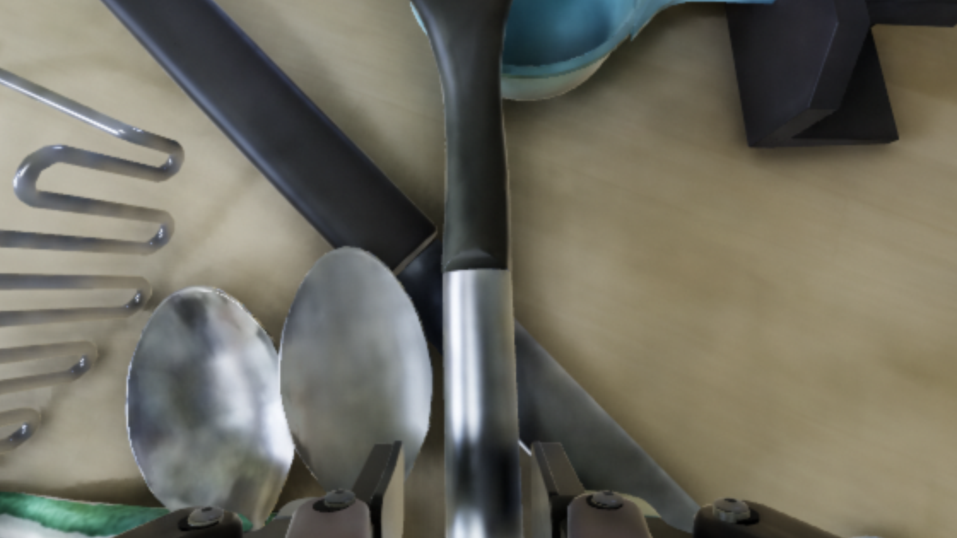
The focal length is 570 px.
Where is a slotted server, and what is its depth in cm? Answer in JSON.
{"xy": [204, 52], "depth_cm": 16.7}
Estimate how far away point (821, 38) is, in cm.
15.1
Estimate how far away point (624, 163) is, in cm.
18.5
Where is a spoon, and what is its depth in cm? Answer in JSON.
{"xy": [383, 373], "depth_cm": 16.3}
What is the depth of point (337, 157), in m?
0.164
